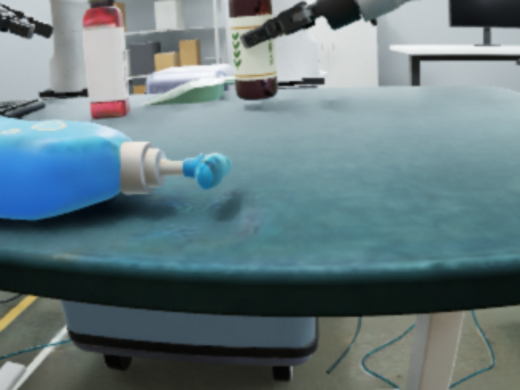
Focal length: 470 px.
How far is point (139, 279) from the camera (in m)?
0.23
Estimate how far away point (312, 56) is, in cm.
99.3
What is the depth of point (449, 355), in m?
0.58
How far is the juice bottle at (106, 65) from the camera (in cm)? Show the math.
Real span ≈ 17.3 cm
Opposite edges: (100, 1), (111, 117)
Apparent span = √((111 - 100)² + (117 - 1)²) = 117 px
Depth = focal length × real span / apparent span = 470 × 17.3 / 117 = 69.5 cm
